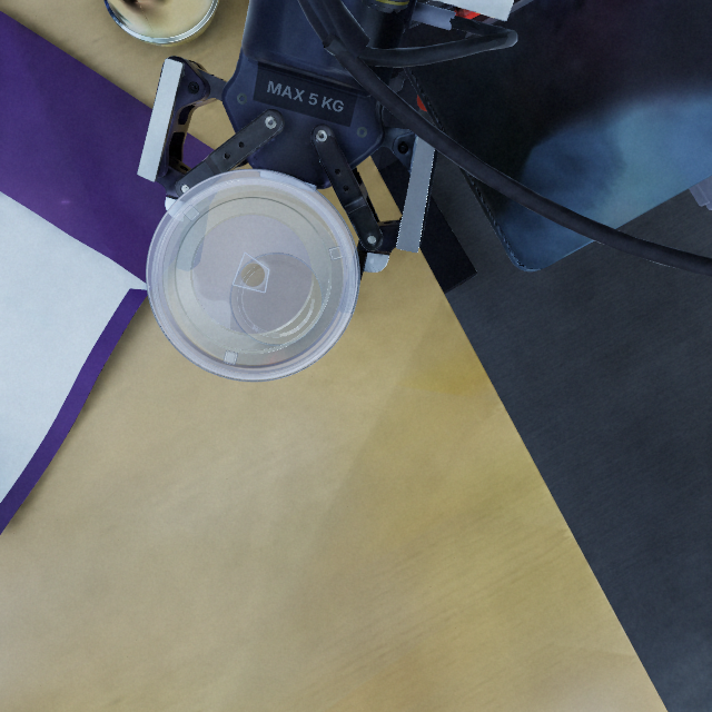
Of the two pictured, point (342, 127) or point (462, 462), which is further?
point (462, 462)

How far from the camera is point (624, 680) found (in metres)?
0.410

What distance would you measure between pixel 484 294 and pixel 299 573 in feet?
2.757

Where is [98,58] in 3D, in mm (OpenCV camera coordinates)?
(-170, -196, 393)

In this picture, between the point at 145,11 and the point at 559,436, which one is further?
the point at 559,436

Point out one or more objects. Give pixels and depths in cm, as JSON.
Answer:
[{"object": "plastic cup", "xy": [303, 319], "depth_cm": 28.2}]

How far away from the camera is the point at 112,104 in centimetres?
38.8

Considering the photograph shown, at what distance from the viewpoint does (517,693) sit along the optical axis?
1.337ft

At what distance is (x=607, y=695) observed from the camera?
0.410m

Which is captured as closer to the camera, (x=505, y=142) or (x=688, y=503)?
(x=505, y=142)

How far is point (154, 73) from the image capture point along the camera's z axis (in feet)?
1.293

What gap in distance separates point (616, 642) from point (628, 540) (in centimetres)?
84.5

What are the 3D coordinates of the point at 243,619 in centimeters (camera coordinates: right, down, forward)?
(-7.6, 17.7, 40.0)

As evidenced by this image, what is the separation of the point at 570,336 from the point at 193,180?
3.226 feet

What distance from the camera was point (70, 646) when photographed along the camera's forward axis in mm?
395

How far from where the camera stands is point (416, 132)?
188 millimetres

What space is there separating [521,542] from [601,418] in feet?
2.735

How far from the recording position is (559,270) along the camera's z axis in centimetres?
115.1
